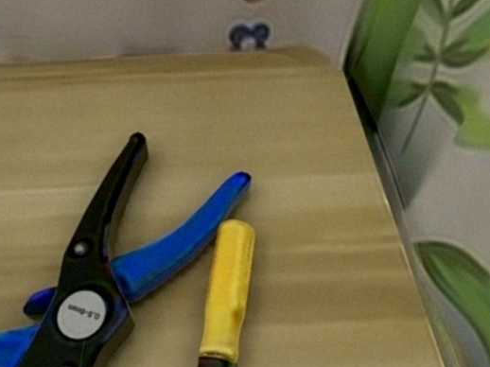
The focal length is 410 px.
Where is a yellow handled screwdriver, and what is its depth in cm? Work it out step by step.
Location: (236, 275)
Edges: (199, 354), (236, 359)
Size in the image = √((236 − 199)² + (359 − 354)²) = 37 px
Physical size ≈ 1.6 cm
Depth = focal length × physical size / size in the image = 410 × 1.6 / 37 = 17.7 cm
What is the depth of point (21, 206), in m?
0.237
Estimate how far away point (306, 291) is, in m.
0.206
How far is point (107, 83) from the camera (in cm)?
29.3
